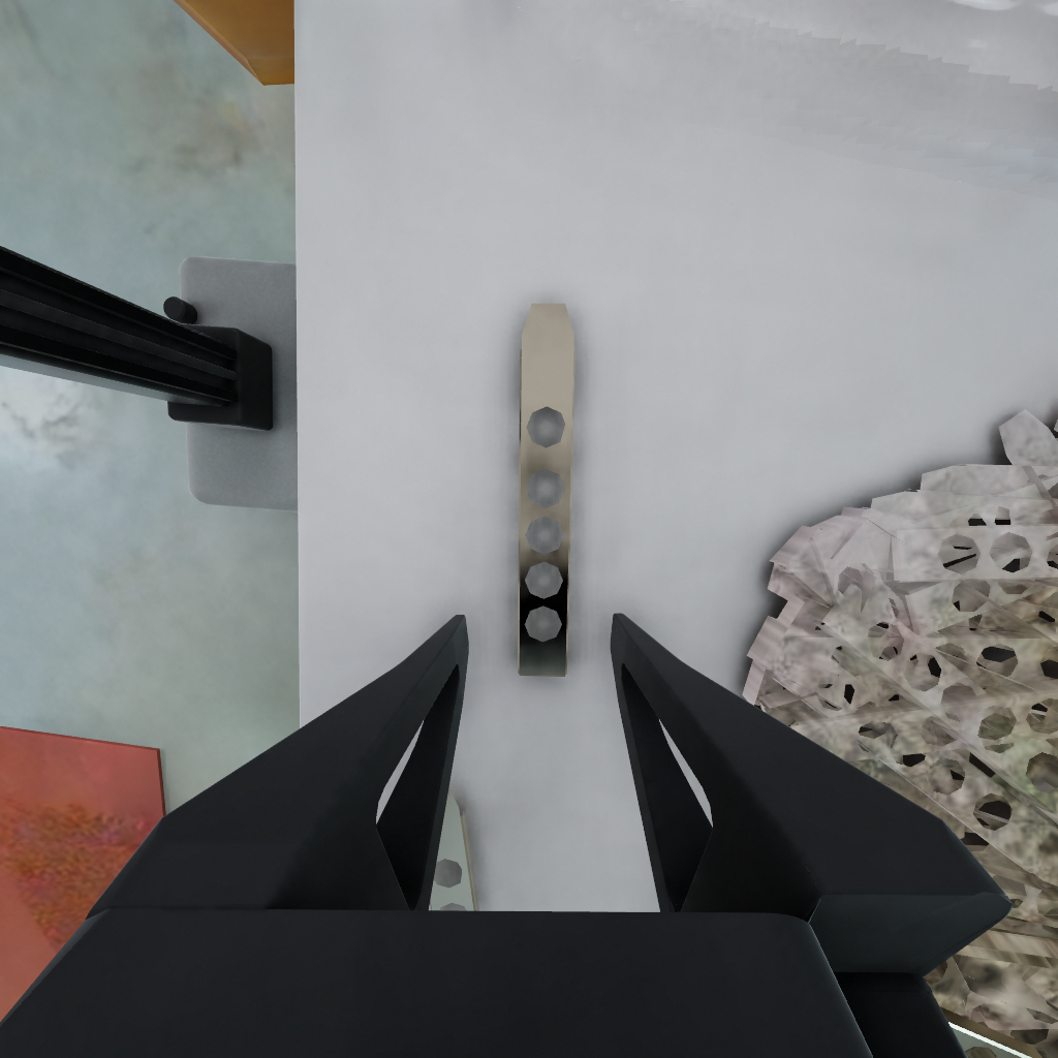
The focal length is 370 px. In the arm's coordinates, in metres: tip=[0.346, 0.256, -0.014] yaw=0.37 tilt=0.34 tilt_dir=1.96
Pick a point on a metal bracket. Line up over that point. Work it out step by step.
Metal bracket: pixel (553, 380)
Going straight down, the gripper lands at: (538, 610)
Offset right in the image ≈ 0.005 m
Offset up in the image ≈ 0.076 m
Image right, in the arm's axes = (cos(yaw), sin(yaw)) = (cos(0.37), sin(0.37)) = (0.932, 0.362)
Image up, in the arm's axes = (-sin(yaw), cos(yaw)) = (-0.362, 0.932)
Move = offset right * image right + offset up * image up = 0.005 * (0.932, 0.362) + 0.076 * (-0.362, 0.932) = (-0.023, 0.073) m
Target = tip + move = (0.346, 0.256) + (-0.023, 0.073) = (0.323, 0.329) m
Length of the move = sqrt((-0.023)^2 + 0.073^2) = 0.077 m
Lined up before the move (within 0.02 m)? 0.077 >= 0.02, so no
